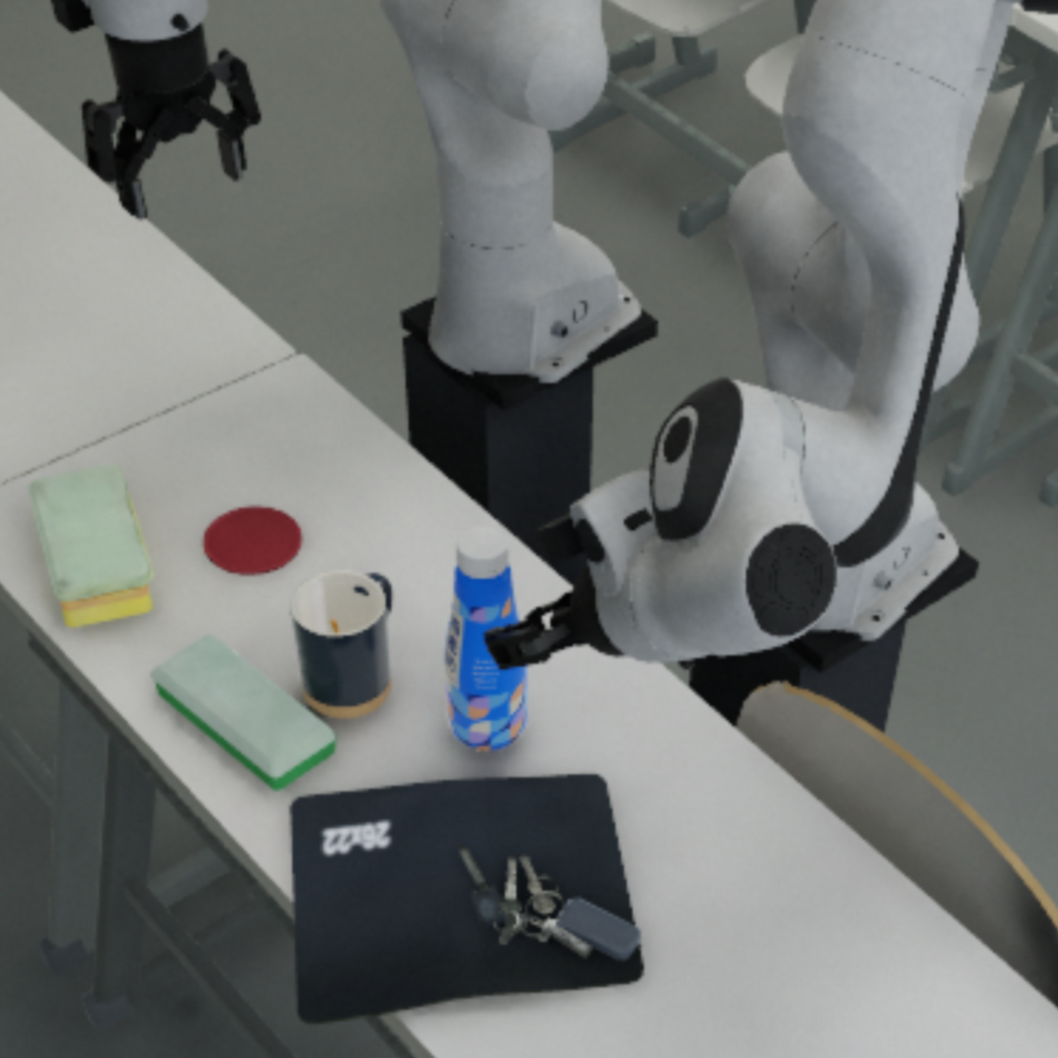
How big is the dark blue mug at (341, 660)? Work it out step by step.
Physical size ≈ 12.4 cm
Edges: (341, 570), (341, 716)
Size in the image = 716 - 570 = 146 px
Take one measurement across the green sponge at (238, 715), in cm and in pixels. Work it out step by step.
Physical size ≈ 6.8 cm
Edges: (217, 742), (269, 679)
Size in the image = √((269 - 217)² + (742 - 679)²) = 82 px
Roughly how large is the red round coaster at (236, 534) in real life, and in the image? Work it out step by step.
Physical size ≈ 8.9 cm
Edges: (204, 540), (302, 540)
Size in the image = 302 - 204 = 98 px
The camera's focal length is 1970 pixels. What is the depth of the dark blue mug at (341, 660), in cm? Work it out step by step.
Distance from the camera = focal length · physical size / size in the image = 1970 · 12.4 / 146 = 167.3 cm
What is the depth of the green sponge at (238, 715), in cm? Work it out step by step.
Distance from the camera = focal length · physical size / size in the image = 1970 · 6.8 / 82 = 163.4 cm
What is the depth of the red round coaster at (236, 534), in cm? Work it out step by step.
Distance from the camera = focal length · physical size / size in the image = 1970 · 8.9 / 98 = 178.9 cm
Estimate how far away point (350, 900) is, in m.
1.554
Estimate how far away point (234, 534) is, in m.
1.817
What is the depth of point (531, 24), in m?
1.679
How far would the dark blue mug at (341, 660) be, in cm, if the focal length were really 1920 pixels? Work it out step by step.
Distance from the camera = focal length · physical size / size in the image = 1920 · 12.4 / 146 = 163.1 cm
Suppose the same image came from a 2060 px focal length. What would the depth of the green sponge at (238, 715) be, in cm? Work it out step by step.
Distance from the camera = focal length · physical size / size in the image = 2060 · 6.8 / 82 = 170.8 cm
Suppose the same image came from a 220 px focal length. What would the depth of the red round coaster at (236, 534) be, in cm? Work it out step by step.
Distance from the camera = focal length · physical size / size in the image = 220 · 8.9 / 98 = 20.0 cm
